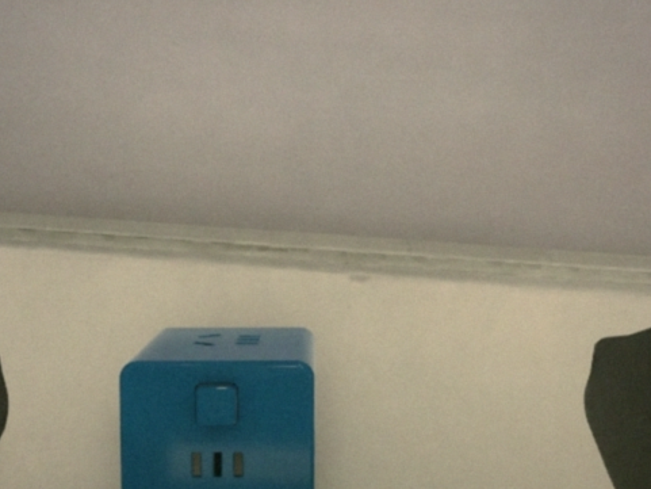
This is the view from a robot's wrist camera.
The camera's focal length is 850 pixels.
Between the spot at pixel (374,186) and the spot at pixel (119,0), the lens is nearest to the spot at pixel (119,0).
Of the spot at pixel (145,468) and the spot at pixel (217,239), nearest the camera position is the spot at pixel (145,468).
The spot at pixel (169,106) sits 39.2 centimeters from the camera.
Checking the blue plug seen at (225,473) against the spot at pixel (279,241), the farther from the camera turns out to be the spot at pixel (279,241).
